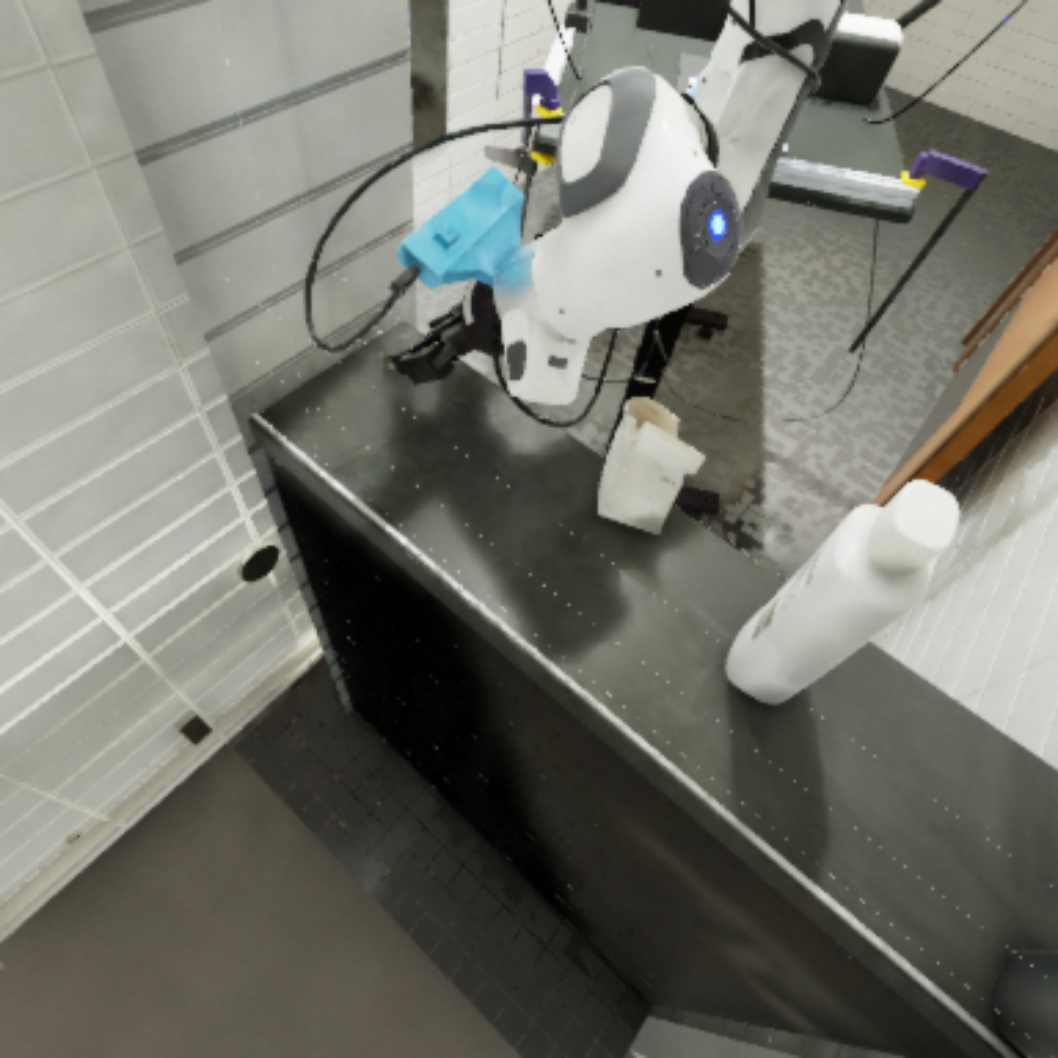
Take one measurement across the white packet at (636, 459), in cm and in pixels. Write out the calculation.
Actual span: about 6.8 cm
Edges: (609, 450), (683, 477)
Apparent span = sqrt((683 - 609)^2 + (477 - 450)^2) = 79 px
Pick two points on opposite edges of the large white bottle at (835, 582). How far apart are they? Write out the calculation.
Actual span: about 6.0 cm
Edges: (810, 559), (884, 627)
Apparent span = sqrt((884 - 810)^2 + (627 - 559)^2) = 100 px
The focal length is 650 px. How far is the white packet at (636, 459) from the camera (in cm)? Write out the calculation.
Distance = focal length * actual span / apparent span = 650 * 6.8 / 79 = 55.9 cm
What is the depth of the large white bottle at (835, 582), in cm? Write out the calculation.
Distance = focal length * actual span / apparent span = 650 * 6.0 / 100 = 39.0 cm
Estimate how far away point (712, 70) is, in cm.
91.4
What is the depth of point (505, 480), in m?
0.632
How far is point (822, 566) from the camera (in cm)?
40.5
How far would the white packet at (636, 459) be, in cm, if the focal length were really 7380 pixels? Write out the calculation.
Distance = focal length * actual span / apparent span = 7380 * 6.8 / 79 = 635.2 cm
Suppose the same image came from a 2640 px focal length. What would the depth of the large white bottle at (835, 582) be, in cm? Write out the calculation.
Distance = focal length * actual span / apparent span = 2640 * 6.0 / 100 = 158.4 cm
